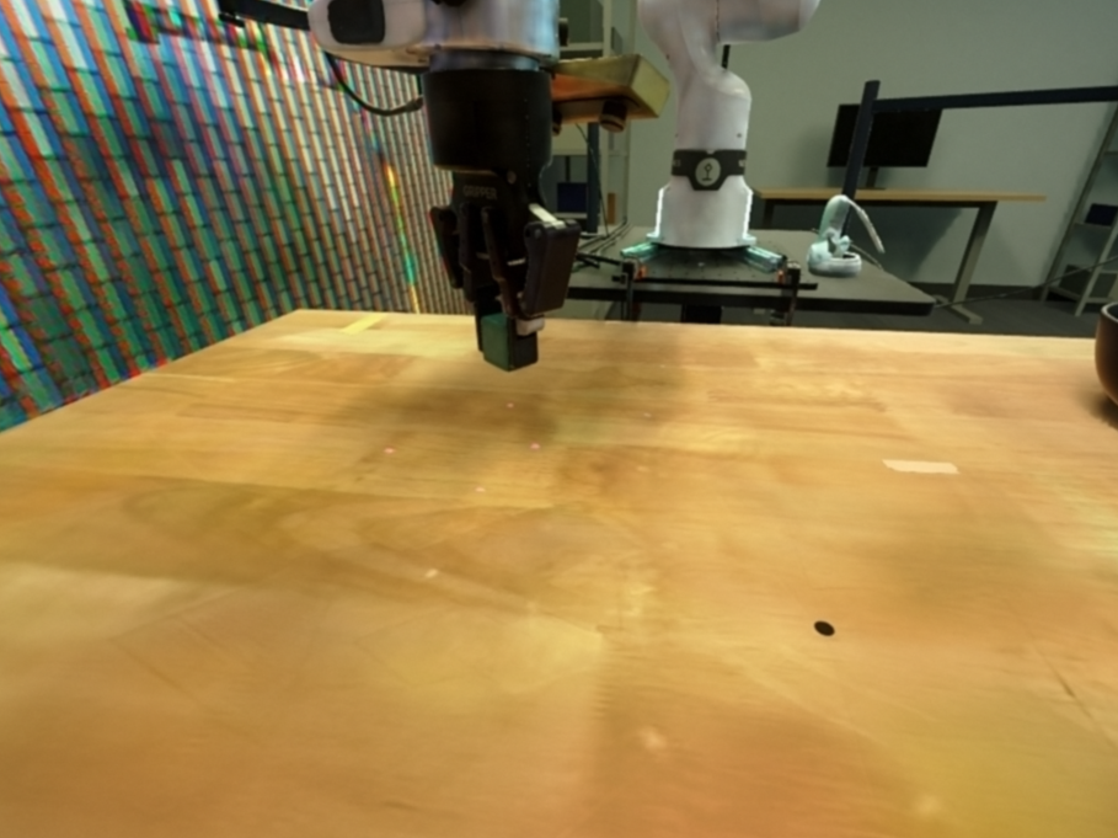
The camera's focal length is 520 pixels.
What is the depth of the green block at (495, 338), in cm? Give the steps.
Actual span ~ 4.1 cm
Edges: (491, 315), (501, 368)
Span in pixels = sqrt((501 - 491)**2 + (368 - 315)**2) = 54 px
Distance from the camera = focal length * actual span / span in pixels = 520 * 4.1 / 54 = 39.5 cm
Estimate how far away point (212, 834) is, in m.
0.15
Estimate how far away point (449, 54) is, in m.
0.28
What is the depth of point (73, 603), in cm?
22.3
